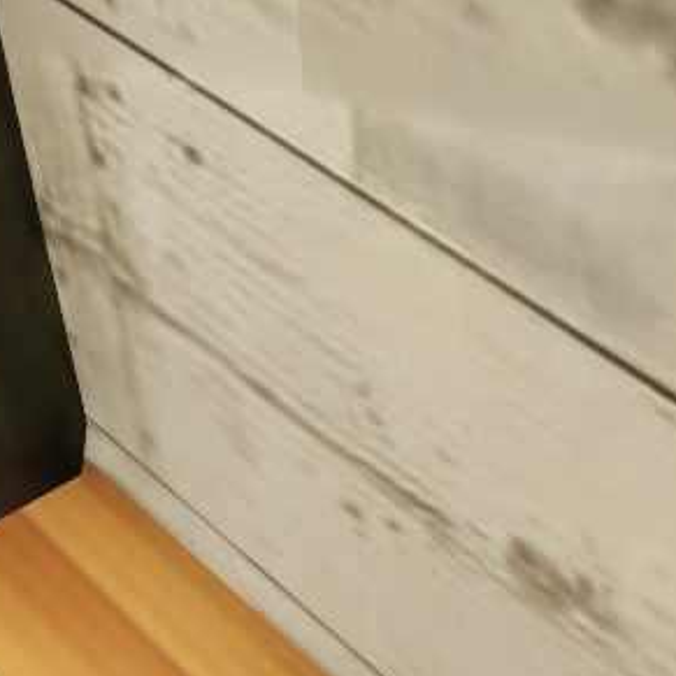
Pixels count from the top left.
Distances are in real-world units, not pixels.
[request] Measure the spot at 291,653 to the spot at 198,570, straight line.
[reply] That's roughly 2.9 cm.
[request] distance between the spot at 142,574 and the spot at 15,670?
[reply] Looks like 3.2 cm.
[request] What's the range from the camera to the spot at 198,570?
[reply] Close to 30.5 cm.
